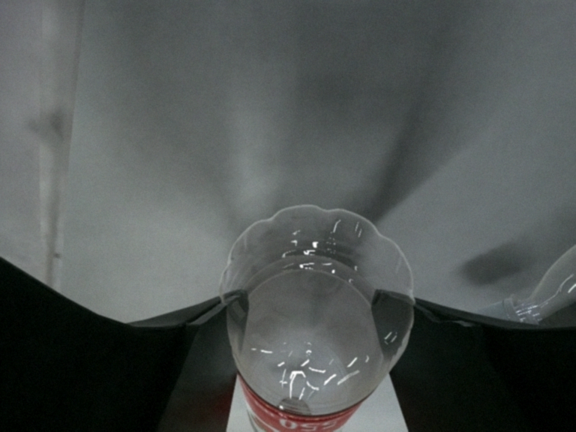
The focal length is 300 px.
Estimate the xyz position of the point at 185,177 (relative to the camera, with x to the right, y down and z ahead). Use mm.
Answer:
(-39, -15, 115)

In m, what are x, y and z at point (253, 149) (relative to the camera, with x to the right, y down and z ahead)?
(-0.012, -0.023, 0.106)

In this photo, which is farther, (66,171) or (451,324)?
(66,171)

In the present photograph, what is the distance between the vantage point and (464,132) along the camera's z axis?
102mm

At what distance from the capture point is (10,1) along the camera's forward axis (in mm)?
75

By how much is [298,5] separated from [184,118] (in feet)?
0.155

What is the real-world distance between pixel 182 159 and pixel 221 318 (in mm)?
59

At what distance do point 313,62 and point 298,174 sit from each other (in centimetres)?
4.0

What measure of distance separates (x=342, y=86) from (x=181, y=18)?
0.155 feet

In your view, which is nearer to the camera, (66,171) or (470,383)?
(470,383)

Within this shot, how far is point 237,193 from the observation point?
12.1cm

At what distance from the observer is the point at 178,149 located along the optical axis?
10.6 centimetres

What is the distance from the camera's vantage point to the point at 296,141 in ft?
0.341

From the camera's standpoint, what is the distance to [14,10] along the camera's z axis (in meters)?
0.076

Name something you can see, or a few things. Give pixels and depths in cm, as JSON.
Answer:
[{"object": "clear plastic bottle", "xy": [302, 342], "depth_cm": 7.7}]

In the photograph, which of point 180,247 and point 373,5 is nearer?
point 373,5

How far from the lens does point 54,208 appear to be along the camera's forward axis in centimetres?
12.6

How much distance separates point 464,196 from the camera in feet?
0.401
